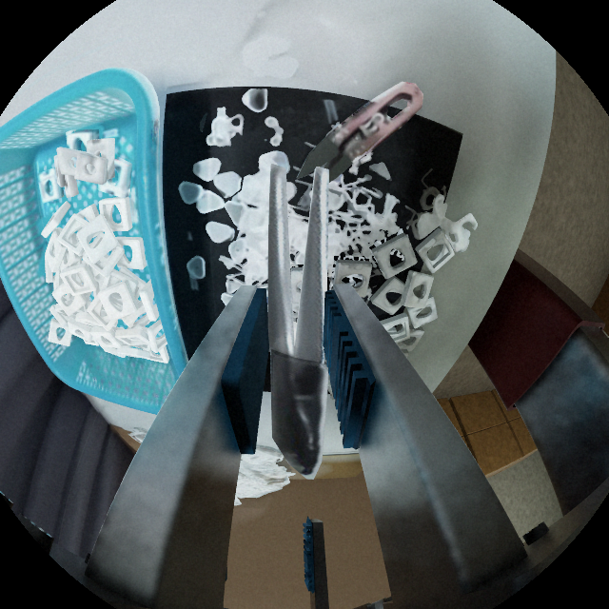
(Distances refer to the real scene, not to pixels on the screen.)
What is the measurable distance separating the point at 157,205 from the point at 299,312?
8.9cm

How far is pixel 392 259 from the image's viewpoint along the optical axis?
187mm

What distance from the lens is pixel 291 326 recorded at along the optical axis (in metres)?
0.082

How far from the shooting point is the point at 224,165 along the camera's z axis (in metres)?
0.141

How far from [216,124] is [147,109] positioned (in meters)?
0.064

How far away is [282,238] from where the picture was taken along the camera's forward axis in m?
0.071

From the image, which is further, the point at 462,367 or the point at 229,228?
the point at 462,367

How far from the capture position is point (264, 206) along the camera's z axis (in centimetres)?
15.8

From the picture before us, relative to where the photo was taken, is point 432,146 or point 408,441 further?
point 432,146

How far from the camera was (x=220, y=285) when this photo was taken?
0.645 ft

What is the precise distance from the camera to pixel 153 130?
0.076m

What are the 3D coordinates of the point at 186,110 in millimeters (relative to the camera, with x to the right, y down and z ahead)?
(-78, -128, 114)

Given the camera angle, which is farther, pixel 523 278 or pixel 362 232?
pixel 523 278

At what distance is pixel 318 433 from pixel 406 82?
21.0cm

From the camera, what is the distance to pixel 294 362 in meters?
0.086

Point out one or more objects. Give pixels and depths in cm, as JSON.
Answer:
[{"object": "tweezers", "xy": [298, 393], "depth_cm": 9.1}, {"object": "black mat", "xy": [319, 117], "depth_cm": 12.5}, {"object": "pink handled scissors", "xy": [347, 151], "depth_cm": 13.4}]

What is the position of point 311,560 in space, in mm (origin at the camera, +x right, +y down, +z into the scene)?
(4, 139, 81)

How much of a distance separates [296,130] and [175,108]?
86 mm
